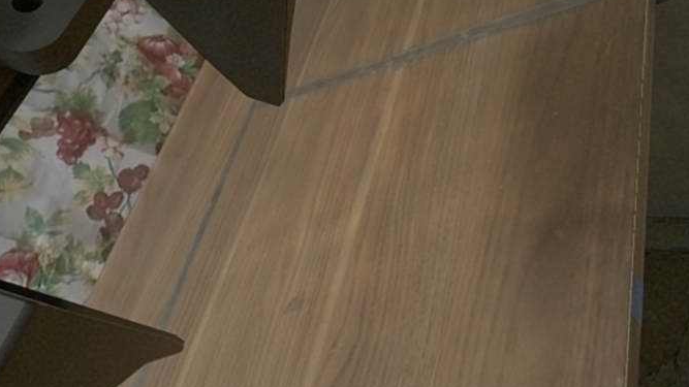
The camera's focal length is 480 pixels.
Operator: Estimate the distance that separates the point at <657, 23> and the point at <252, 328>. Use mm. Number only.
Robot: 643
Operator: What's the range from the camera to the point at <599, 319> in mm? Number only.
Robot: 270
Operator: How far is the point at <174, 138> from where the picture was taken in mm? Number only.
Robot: 827
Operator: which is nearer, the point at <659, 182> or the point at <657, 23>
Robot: point at <657, 23>
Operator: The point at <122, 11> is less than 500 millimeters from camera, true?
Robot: no
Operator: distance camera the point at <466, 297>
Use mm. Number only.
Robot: 328
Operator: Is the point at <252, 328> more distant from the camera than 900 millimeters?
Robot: no
